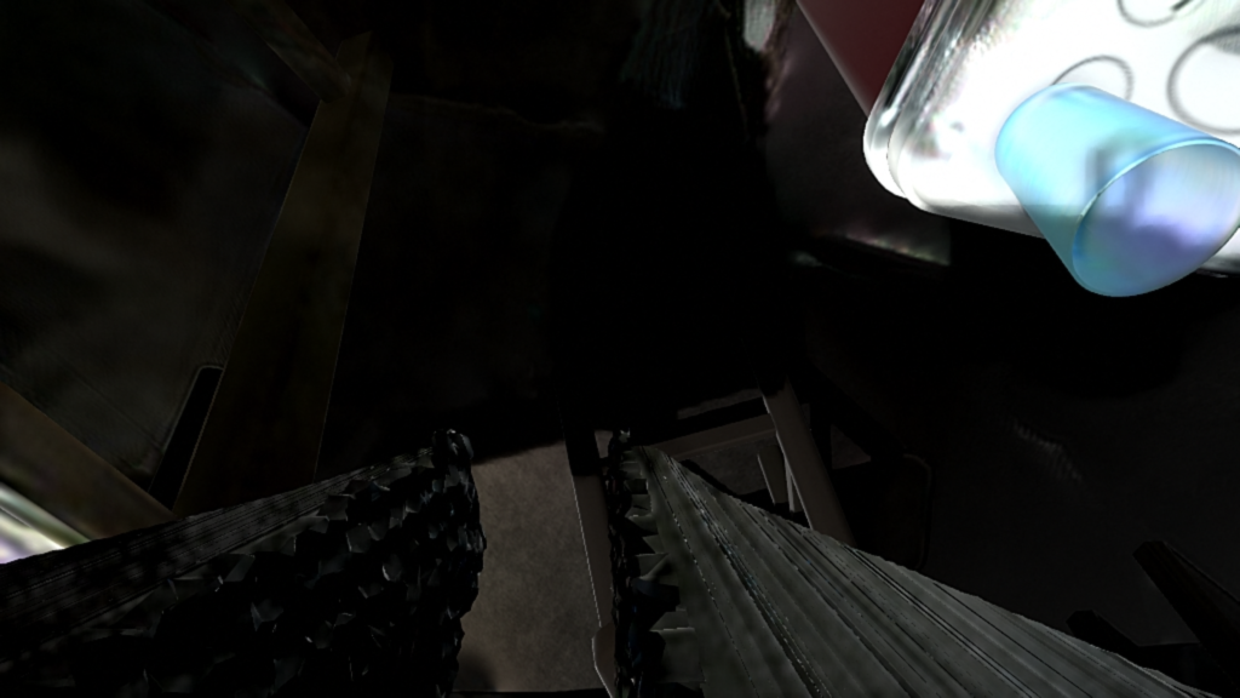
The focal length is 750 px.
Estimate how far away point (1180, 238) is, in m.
0.334
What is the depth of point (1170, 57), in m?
0.357
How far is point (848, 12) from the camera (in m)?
0.519
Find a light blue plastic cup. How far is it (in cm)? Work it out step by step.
Pixel: (1062, 156)
Edge pixels: (1076, 282), (1148, 109)
Apparent size = √((1148 - 1076)² + (282 - 109)²) = 187 px
Actual size ≈ 7.6 cm
Depth = focal length · actual size / apparent size = 750 · 7.6 / 187 = 30.5 cm
